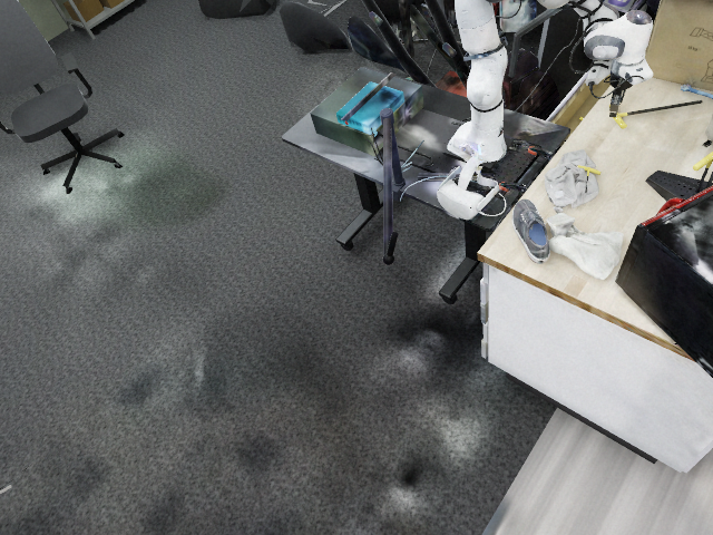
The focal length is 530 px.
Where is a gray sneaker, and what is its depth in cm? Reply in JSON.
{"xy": [523, 222], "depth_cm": 161.7}
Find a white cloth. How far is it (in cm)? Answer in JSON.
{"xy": [601, 260], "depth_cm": 151.1}
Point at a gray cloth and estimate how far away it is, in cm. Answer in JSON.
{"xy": [567, 185], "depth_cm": 167.8}
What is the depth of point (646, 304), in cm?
137.7
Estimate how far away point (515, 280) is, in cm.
167.2
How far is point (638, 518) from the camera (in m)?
1.887
